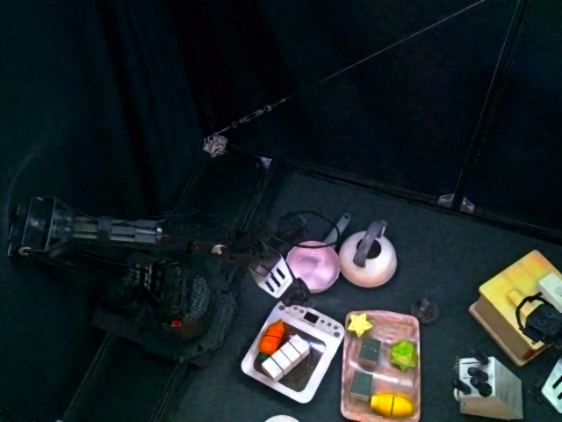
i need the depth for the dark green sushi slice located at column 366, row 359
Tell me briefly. 3.9 feet.
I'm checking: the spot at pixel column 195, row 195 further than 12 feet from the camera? no
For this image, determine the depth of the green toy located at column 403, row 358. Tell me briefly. Depth: 3.9 feet.
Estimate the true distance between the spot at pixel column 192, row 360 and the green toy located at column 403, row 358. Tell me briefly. ~1.4 feet
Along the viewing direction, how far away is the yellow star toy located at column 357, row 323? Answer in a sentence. The depth is 4.1 feet.
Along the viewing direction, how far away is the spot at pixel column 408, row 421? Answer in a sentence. It's roughly 3.8 feet from the lens.
